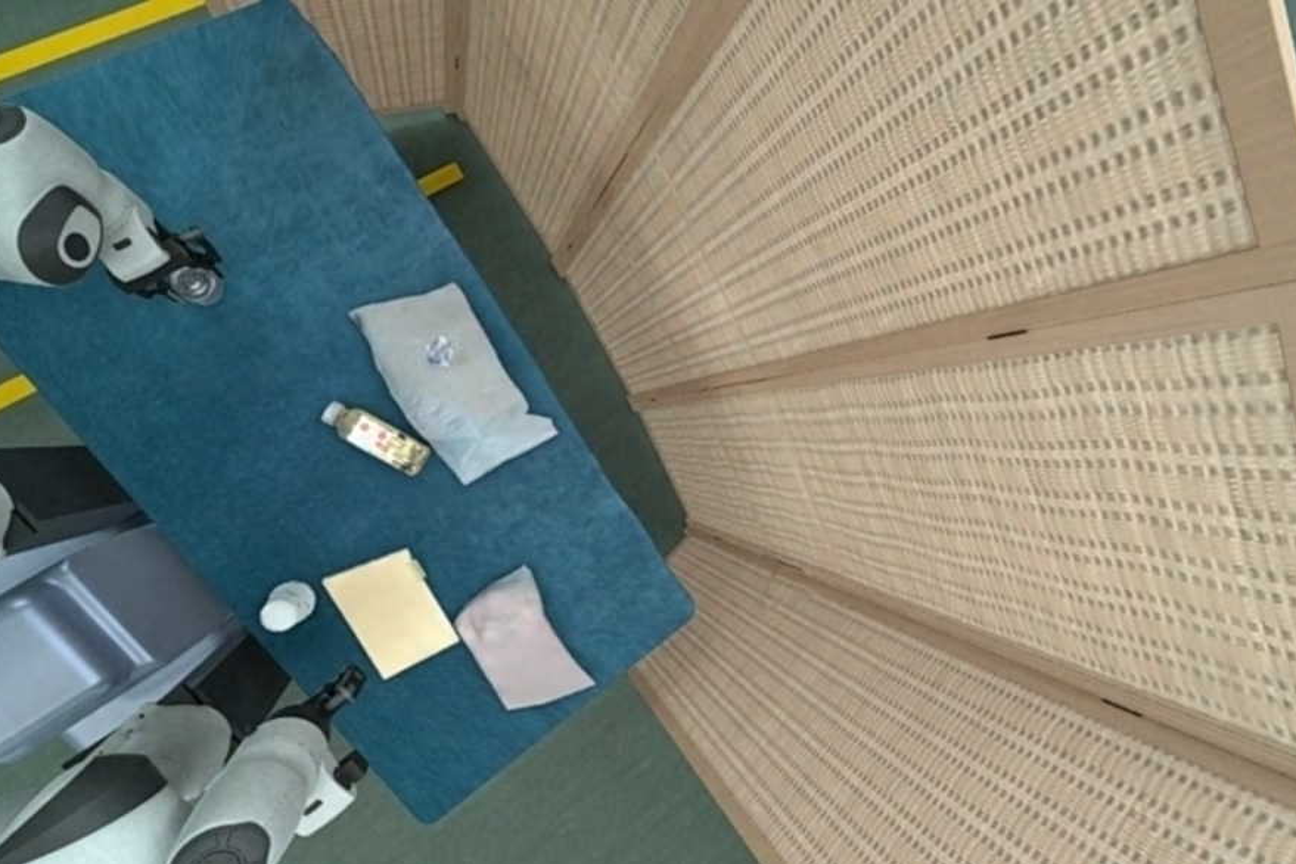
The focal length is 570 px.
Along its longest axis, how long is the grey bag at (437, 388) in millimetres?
353

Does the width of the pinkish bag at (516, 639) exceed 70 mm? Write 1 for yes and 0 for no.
1

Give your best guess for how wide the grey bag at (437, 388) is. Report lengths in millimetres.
201

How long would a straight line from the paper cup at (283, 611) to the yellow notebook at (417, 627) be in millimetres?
231

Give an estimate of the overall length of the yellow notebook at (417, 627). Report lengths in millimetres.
216

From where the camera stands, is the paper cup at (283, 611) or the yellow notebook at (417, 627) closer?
paper cup

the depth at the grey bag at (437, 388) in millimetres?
1048

